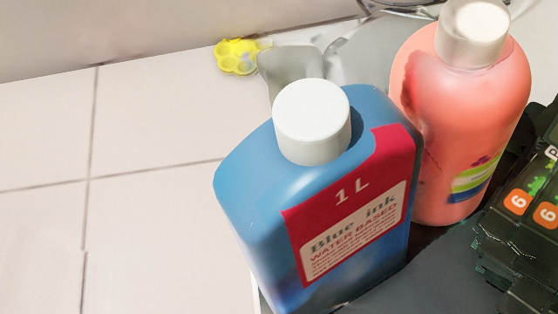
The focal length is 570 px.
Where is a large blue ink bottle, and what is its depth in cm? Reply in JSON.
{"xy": [345, 249], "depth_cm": 32.7}
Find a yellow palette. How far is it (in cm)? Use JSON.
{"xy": [234, 58], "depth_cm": 86.6}
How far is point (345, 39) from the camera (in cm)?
79.3
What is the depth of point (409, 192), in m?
0.311
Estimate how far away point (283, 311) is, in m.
0.353
